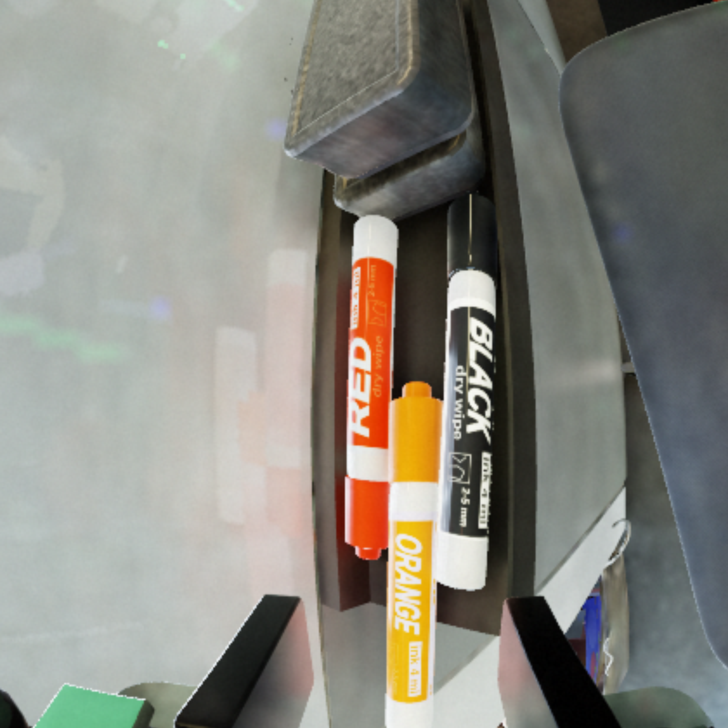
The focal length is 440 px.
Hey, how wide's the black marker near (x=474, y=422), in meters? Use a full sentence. Side to side, the width of the black marker near (x=474, y=422) is about 0.014 meters.
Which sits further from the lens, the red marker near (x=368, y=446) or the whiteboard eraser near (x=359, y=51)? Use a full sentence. From the camera's viewpoint, the farther of the whiteboard eraser near (x=359, y=51) and the red marker near (x=368, y=446) is the red marker.
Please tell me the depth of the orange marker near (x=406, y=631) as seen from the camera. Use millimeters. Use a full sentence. Seen from the camera, the orange marker near (x=406, y=631) lies at a depth of 118 millimeters.
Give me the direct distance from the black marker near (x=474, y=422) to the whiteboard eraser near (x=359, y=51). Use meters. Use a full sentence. As the crow flies, the black marker near (x=474, y=422) to the whiteboard eraser near (x=359, y=51) is 0.110 meters.
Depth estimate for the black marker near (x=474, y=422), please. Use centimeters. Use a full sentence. From where the picture was taken, the black marker near (x=474, y=422) is about 11.7 centimeters away.
